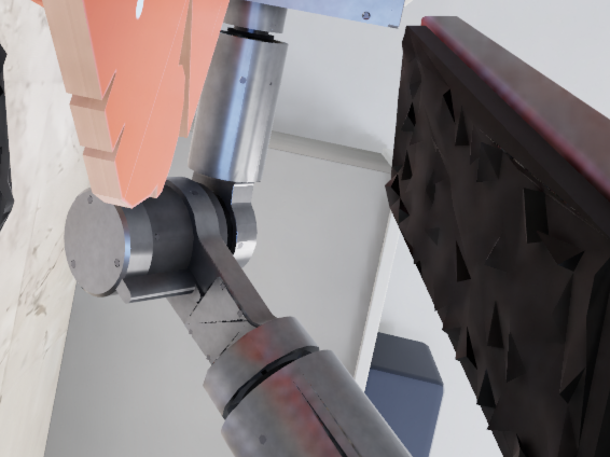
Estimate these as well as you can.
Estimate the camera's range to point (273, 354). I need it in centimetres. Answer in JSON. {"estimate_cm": 41.5}
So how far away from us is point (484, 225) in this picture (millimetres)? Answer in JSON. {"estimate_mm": 64}
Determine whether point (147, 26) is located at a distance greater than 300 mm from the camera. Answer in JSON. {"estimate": false}
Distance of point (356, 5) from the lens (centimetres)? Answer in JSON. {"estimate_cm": 44.8}
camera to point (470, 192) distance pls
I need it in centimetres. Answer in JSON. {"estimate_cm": 6.7}
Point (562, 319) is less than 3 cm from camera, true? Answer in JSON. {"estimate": false}
